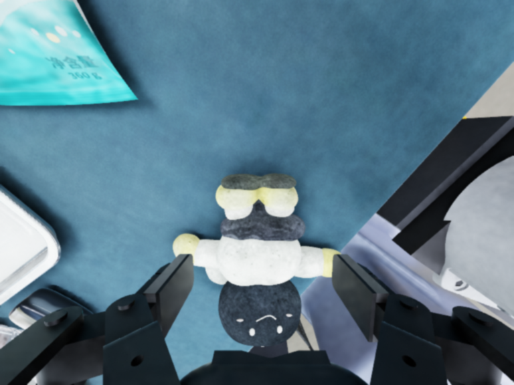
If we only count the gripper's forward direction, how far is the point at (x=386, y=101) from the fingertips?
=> The forward distance from the fingertips along the gripper's pointing direction to the point at (x=386, y=101) is 5.9 centimetres.
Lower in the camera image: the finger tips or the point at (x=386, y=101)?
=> The finger tips are lower in the camera image.
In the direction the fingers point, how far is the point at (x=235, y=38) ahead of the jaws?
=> For the fingertips to be even with the point at (x=235, y=38), the arm must advance 5.0 centimetres.
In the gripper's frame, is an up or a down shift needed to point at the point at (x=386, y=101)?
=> To aim directly at the point at (x=386, y=101), the end effector must shift, in its own frame, up.
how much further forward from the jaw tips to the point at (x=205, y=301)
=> The along-axis distance from the fingertips to the point at (x=205, y=301) works out to 11.0 centimetres.
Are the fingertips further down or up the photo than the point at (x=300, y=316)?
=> In the photo, the fingertips appear further up.
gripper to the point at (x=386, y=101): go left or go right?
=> Relative to the gripper, the point at (x=386, y=101) is on the right.
